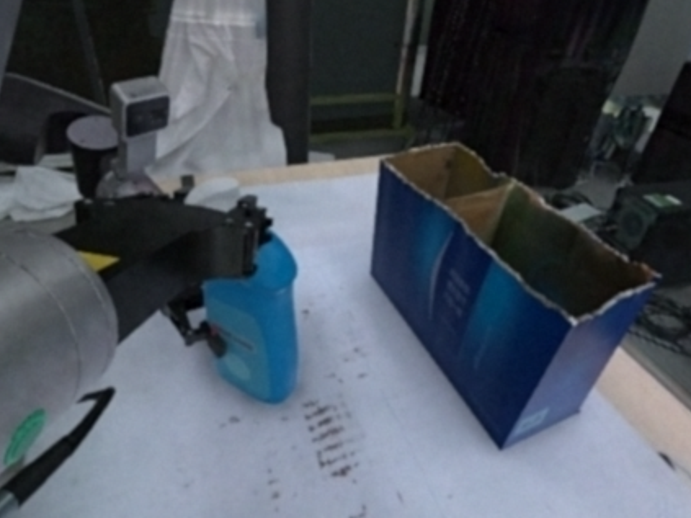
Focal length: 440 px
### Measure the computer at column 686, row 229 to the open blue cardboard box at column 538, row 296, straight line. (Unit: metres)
1.527

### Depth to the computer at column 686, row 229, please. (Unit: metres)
1.475

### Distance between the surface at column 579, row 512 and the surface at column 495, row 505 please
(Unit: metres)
0.064

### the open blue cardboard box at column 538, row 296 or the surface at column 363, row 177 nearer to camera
open blue cardboard box at column 538, row 296

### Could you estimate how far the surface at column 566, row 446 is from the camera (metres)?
0.408

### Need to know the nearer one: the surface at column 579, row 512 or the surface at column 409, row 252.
surface at column 579, row 512

